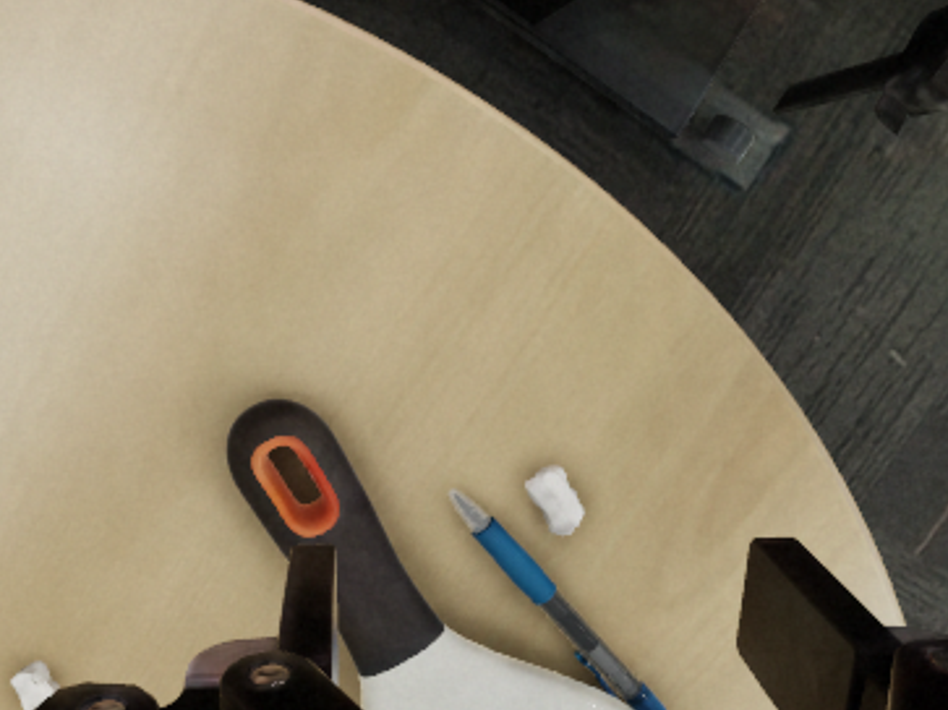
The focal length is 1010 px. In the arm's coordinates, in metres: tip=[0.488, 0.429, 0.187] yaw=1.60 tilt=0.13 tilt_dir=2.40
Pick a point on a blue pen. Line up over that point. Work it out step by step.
Blue pen: pixel (607, 659)
Going straight down, the gripper lands at: (387, 376)
Error right in the picture ≈ 0.086 m
Error up in the picture ≈ -0.113 m
Picture right, in the arm's axes = (cos(yaw), sin(yaw)) = (cos(1.60), sin(1.60)) = (-0.029, 1.000)
Picture up, in the arm's axes = (-sin(yaw), cos(yaw)) = (-1.000, -0.029)
Move = error right × picture right + error up × picture up = 0.086 × (-0.029, 1.000) + (-0.113) × (-1.000, -0.029) = (0.111, 0.089) m
New position = tip + move = (0.488, 0.429) + (0.111, 0.089) = (0.599, 0.518) m
Length of the move = √(0.111² + 0.089²) = 0.142 m
Lined up before moving (within 0.02 m)? 0.142 ≥ 0.02, so no
